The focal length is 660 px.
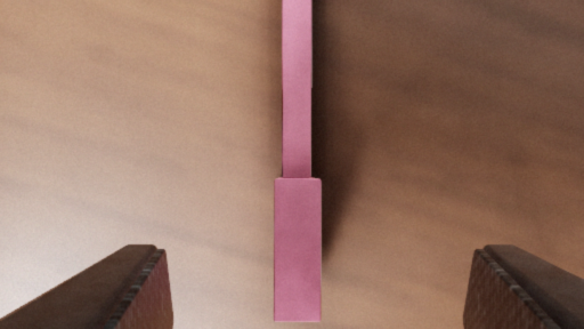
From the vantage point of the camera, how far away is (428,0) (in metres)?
0.140

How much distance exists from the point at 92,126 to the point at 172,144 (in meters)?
0.018

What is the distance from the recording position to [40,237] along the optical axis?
145mm

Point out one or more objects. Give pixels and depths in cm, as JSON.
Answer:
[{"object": "pink block", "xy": [299, 286], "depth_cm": 11.1}]

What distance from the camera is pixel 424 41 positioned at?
141 millimetres

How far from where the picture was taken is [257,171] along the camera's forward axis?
144 millimetres

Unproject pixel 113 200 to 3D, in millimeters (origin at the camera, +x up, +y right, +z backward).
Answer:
(-8, -39, -144)

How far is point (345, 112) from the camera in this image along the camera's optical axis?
0.142 m

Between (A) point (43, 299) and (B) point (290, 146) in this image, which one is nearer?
(A) point (43, 299)

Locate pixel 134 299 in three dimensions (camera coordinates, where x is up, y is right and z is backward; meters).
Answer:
(-0.015, -0.018, -0.073)

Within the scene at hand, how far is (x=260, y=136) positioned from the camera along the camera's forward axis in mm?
143

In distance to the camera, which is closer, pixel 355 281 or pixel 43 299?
pixel 43 299

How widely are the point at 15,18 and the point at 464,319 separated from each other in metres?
0.109

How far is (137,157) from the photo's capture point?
0.470 feet

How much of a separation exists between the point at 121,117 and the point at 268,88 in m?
0.032

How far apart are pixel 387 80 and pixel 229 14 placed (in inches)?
1.44

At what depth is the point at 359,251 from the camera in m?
0.146
